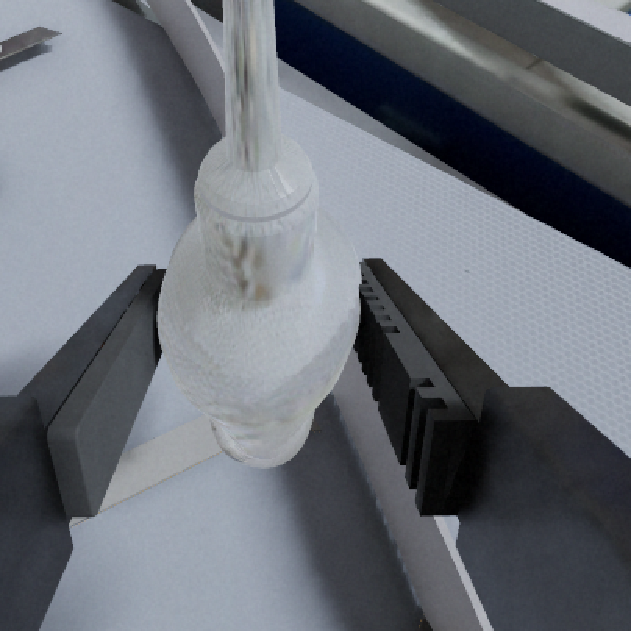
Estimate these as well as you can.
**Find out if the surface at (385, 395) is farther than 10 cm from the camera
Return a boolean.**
False

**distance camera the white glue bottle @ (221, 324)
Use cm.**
The camera is separated from the white glue bottle @ (221, 324) by 7.1 cm.

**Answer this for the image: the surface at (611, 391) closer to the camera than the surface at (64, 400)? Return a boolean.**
False

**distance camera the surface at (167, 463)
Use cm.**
The distance from the camera to the surface at (167, 463) comes out to 19.0 cm.

